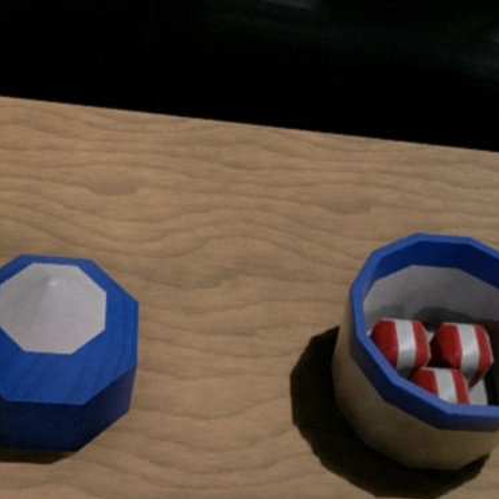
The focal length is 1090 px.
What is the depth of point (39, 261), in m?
0.238
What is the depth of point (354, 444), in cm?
25.0
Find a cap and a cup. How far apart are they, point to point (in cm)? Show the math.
Cap: pixel (42, 343), depth ≈ 22.2 cm
Cup: pixel (441, 269), depth ≈ 25.7 cm
Difference across the image ≈ 9.1 cm
Depth difference = 25.7 − 22.2 = 3.5 cm
Distance = √(difference across the image² + depth difference²) = √(9.1² + 3.5²) = 9.7 cm
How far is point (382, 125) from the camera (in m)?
0.547
